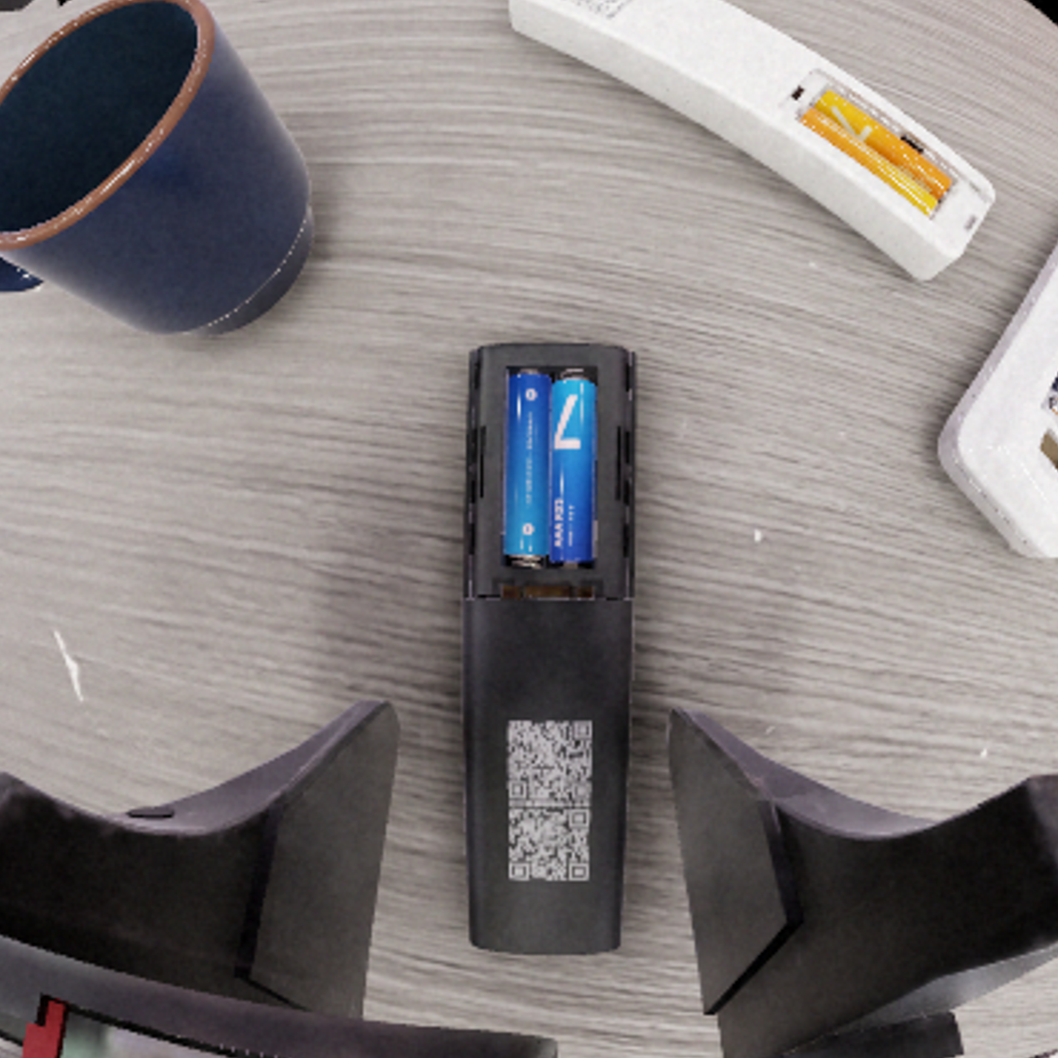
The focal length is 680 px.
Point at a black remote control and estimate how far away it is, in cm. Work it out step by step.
Pixel: (556, 870)
Edge pixels: (463, 647), (631, 650)
Span in the image = √((631 − 463)² + (650 − 647)²) = 168 px
Actual span ≈ 3.8 cm
Depth = focal length × actual span / span in the image = 680 × 3.8 / 168 = 15.4 cm
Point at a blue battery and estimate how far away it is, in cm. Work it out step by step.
Pixel: (530, 390)
Edge pixels: (526, 557), (530, 372)
Span in the image = √((530 − 526)² + (557 − 372)²) = 185 px
Actual span ≈ 4.3 cm
Depth = focal length × actual span / span in the image = 680 × 4.3 / 185 = 15.8 cm
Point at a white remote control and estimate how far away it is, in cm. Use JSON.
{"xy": [561, 7], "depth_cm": 13.2}
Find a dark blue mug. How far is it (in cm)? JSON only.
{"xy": [127, 184], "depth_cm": 8.1}
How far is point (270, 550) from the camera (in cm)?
16.5
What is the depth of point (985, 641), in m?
0.169
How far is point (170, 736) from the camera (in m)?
0.168
